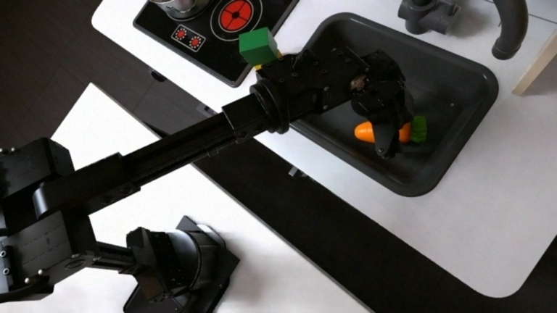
**In this image, is the tap lever at (445, 18) over 0.2 metres away from the camera?
(A) Yes
(B) No**
(A) Yes

**Hey, which is nearer the camera, the tap spout at (502, 51) or the green block at (260, 45)?
(A) the tap spout
(B) the green block**
(A) the tap spout

**If you measured from the camera, would pixel (93, 139) or pixel (17, 213) be closer?
(A) pixel (93, 139)
(B) pixel (17, 213)**
(B) pixel (17, 213)

**Say whether pixel (215, 163) is located less than 1.7 metres from the camera that shot this.
(A) No
(B) Yes**
(B) Yes

